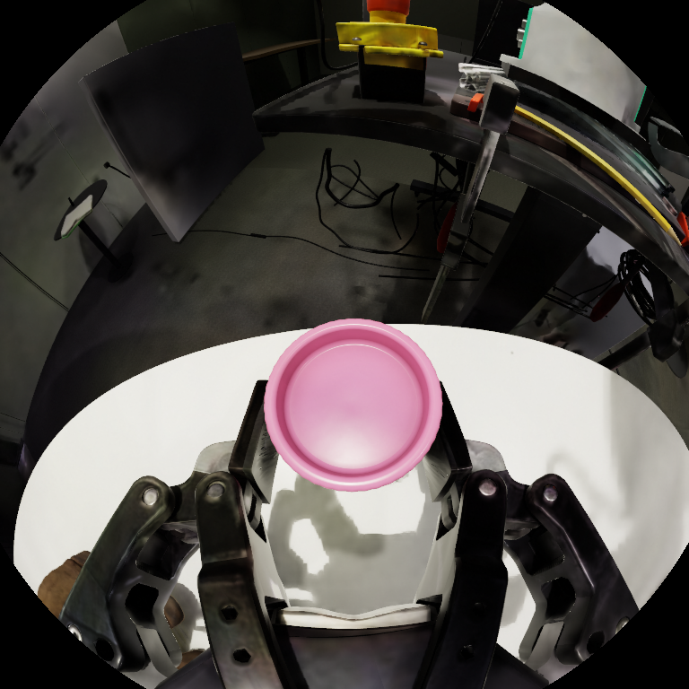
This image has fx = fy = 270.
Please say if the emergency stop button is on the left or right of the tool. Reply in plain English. Confirmed: right.
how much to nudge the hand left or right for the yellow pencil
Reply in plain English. Should be 165 mm to the right.
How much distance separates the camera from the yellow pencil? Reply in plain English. Close to 107 mm.
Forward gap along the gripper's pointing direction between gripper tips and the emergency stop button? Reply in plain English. Looks like 143 mm.
